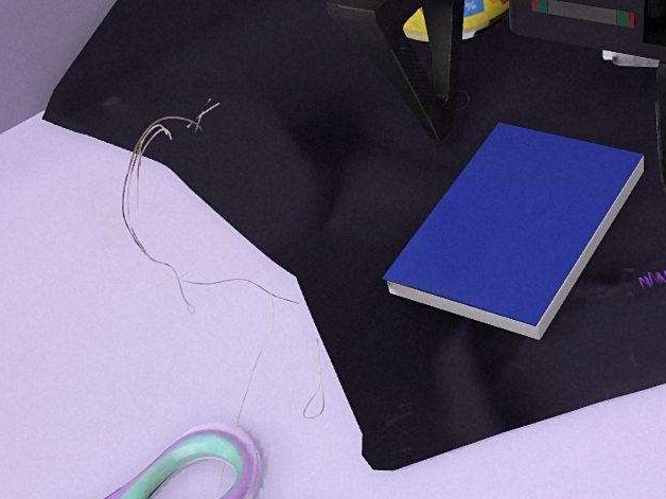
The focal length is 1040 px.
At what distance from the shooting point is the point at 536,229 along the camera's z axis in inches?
15.07

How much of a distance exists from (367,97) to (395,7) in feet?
0.343

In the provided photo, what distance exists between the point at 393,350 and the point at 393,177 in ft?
0.299

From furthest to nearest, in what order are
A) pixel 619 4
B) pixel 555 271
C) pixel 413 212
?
1. pixel 413 212
2. pixel 555 271
3. pixel 619 4

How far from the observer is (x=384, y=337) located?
37.6cm

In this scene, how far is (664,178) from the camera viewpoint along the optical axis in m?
0.364

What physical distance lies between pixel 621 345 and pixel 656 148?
0.100m

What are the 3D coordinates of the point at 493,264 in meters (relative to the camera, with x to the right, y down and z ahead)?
(0.059, 0.005, 0.376)

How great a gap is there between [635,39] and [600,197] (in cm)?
8.9

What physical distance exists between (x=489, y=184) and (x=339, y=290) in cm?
7.2

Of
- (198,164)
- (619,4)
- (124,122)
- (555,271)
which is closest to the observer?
(619,4)

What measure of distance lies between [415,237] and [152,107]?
6.80 inches

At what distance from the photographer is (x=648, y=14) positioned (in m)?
0.304

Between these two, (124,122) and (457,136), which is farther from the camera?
(124,122)

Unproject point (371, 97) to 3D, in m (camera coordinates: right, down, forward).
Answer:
(0.018, -0.068, 0.473)

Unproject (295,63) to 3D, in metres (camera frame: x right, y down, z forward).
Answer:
(-0.018, -0.089, 0.503)

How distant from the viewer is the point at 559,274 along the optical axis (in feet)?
1.198

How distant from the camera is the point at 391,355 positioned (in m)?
0.370

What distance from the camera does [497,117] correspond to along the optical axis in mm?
445

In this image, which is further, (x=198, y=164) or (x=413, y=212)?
(x=198, y=164)

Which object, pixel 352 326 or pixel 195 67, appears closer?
pixel 352 326

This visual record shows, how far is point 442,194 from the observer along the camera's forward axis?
0.420 metres

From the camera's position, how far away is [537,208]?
39.0cm
